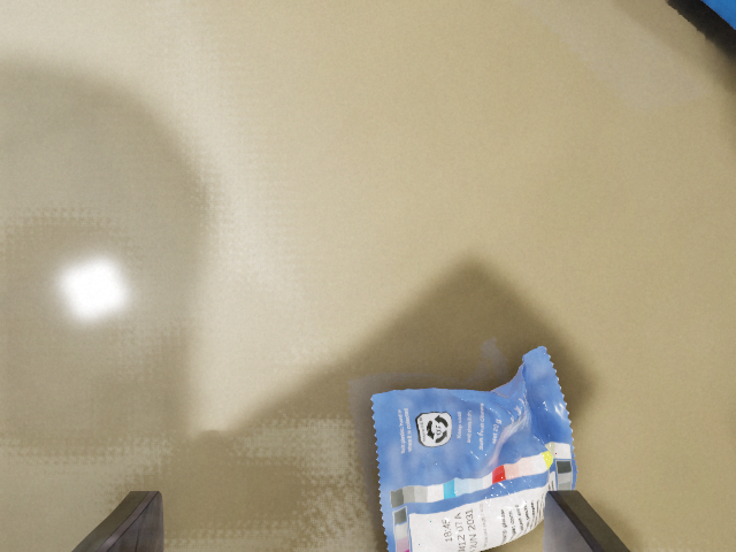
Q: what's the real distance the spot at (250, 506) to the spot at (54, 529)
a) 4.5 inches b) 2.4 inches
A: b) 2.4 inches
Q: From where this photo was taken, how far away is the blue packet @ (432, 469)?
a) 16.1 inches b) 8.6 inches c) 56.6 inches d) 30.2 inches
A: b) 8.6 inches
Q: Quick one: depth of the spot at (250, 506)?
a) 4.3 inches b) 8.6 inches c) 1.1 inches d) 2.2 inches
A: b) 8.6 inches
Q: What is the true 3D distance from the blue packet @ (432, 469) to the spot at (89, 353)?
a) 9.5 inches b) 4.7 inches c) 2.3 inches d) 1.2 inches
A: b) 4.7 inches
